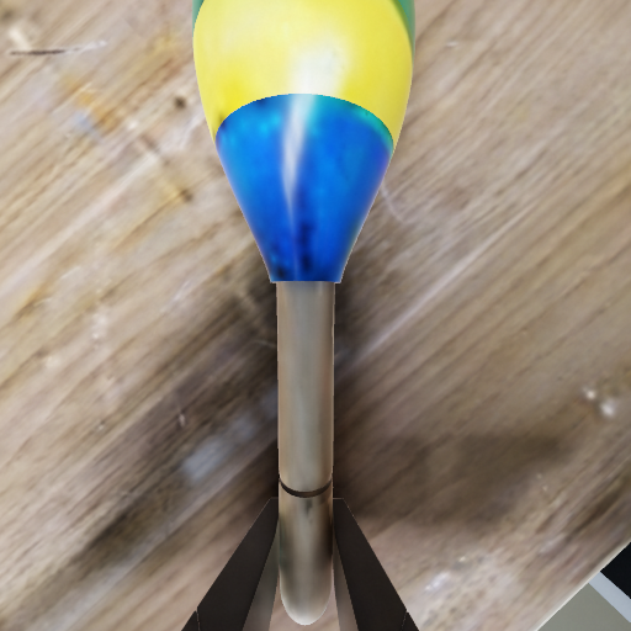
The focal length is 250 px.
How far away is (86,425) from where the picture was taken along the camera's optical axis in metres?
0.090

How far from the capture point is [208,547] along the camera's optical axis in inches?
3.43

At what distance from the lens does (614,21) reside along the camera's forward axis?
0.092 meters

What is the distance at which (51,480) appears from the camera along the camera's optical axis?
0.292 feet

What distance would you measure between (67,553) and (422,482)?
12.9cm

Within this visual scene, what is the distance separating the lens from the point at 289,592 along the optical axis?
0.071m

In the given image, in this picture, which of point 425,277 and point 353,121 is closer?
point 353,121

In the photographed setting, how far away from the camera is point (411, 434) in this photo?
0.088m

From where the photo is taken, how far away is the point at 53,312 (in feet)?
0.300

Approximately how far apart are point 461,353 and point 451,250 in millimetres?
37

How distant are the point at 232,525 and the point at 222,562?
0.043 feet

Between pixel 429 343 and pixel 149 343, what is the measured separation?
102 millimetres

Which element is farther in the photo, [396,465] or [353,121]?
[396,465]

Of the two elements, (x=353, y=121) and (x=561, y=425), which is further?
(x=561, y=425)

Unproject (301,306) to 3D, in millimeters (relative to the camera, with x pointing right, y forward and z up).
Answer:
(-4, 63, 2)

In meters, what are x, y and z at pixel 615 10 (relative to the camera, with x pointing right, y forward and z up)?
(0.113, 0.093, 0.115)

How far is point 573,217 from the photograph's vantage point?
9.0cm
